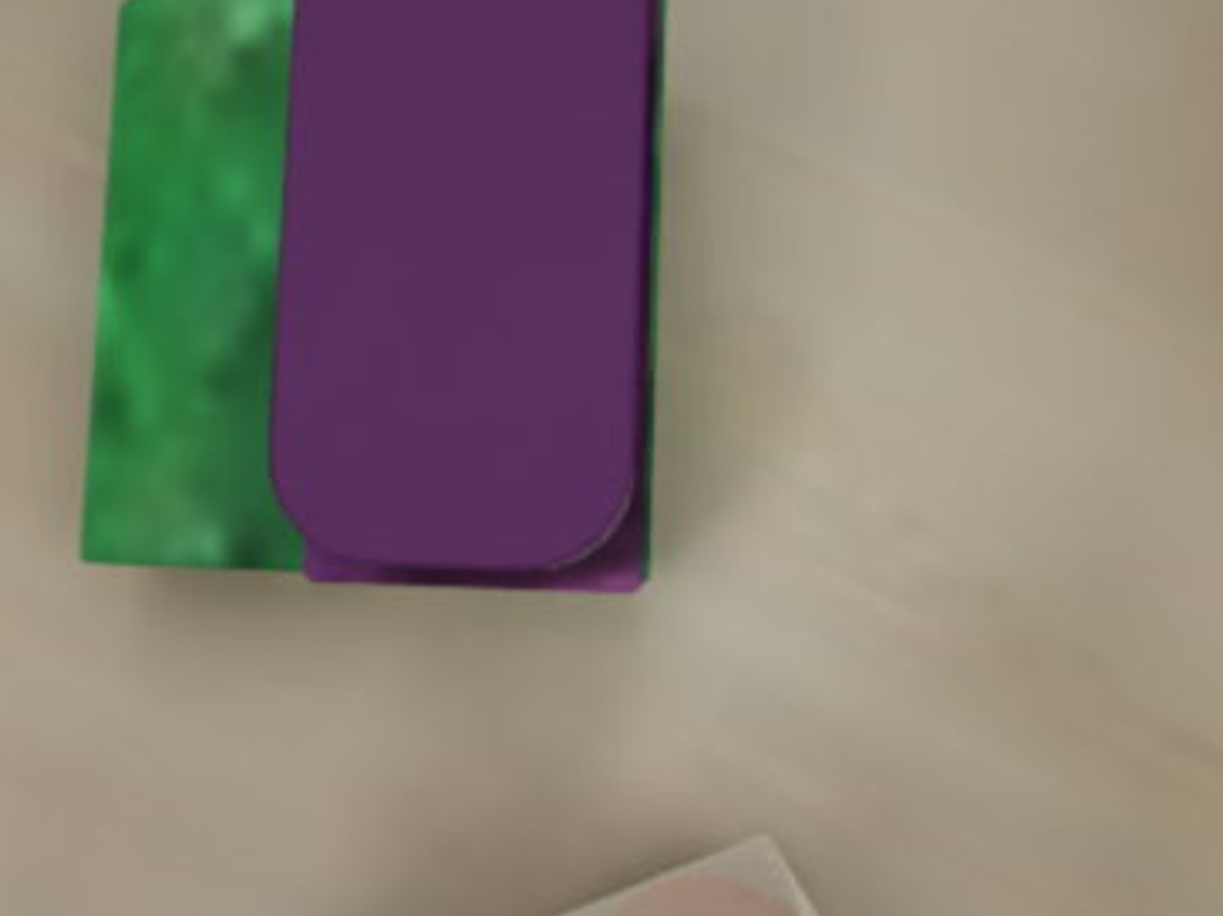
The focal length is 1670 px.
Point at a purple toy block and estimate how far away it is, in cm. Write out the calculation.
Location: (537, 153)
Edges: (283, 202), (653, 213)
Span in the image = √((653 − 283)² + (213 − 202)²) = 370 px
Physical span ≈ 2.9 cm
Depth = focal length × physical span ÷ span in the image = 1670 × 2.9 ÷ 370 = 13.1 cm
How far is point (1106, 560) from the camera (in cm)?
20.3
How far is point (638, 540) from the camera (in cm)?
14.9
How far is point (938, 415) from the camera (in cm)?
20.6
